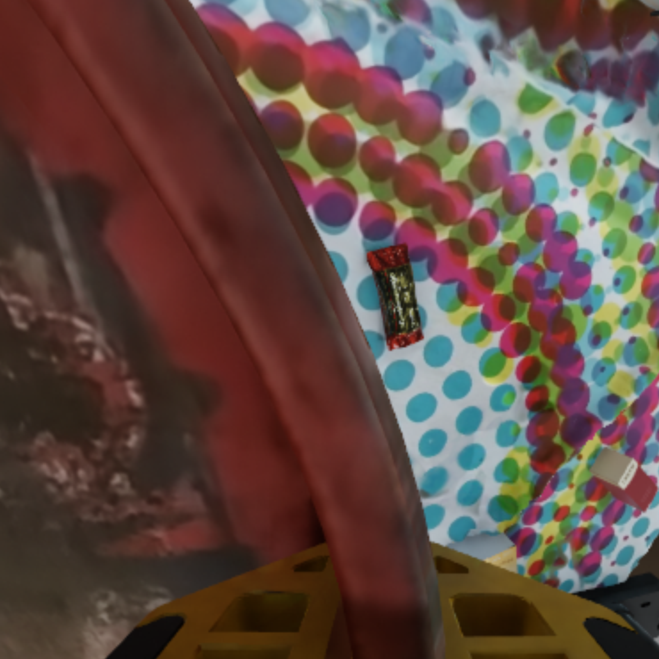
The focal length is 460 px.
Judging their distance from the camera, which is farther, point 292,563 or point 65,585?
point 65,585

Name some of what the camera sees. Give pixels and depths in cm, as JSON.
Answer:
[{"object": "dark red small box", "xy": [624, 476], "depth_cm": 38.0}]

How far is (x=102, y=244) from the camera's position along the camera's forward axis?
0.283ft

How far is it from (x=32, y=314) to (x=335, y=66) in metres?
0.237

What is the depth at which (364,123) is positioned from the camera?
0.282 m

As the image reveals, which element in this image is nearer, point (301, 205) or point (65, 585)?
point (301, 205)

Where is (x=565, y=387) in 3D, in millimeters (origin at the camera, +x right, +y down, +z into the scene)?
(207, 51, 377)

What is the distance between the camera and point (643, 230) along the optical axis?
356 millimetres

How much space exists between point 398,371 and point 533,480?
0.171 metres

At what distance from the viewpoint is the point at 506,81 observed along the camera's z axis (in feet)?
0.944

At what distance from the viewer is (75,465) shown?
0.103 metres

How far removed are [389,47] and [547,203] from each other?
0.157 metres

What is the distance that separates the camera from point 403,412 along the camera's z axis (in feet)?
1.122

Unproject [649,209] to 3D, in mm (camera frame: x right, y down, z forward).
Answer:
(261, -96, 351)

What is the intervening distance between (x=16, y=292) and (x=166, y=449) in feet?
0.135

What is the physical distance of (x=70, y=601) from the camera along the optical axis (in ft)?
0.380

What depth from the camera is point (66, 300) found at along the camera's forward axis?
92 millimetres

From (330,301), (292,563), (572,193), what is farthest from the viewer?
(572,193)
